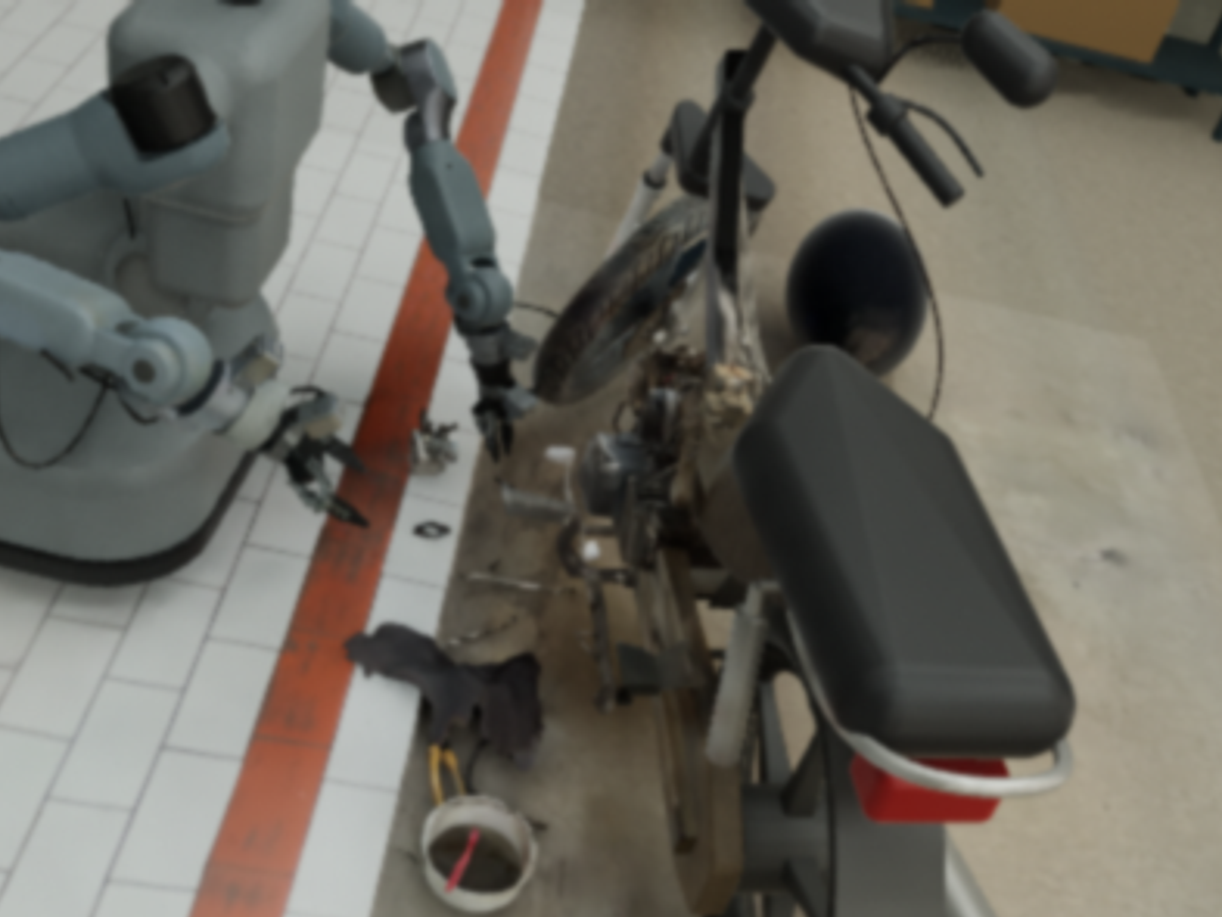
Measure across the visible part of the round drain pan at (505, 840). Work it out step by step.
Actual size ≈ 15.1 cm
Edges: (433, 811), (515, 893)
Apparent size = √((515 - 433)² + (893 - 811)²) = 116 px
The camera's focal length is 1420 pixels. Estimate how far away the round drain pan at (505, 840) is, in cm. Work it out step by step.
Distance = focal length · actual size / apparent size = 1420 · 15.1 / 116 = 184.8 cm
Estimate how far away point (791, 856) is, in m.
1.56
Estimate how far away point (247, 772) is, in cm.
184.8
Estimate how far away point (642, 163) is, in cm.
355.1
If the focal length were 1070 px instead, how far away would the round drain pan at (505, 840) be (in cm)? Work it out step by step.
Distance = focal length · actual size / apparent size = 1070 · 15.1 / 116 = 139.3 cm
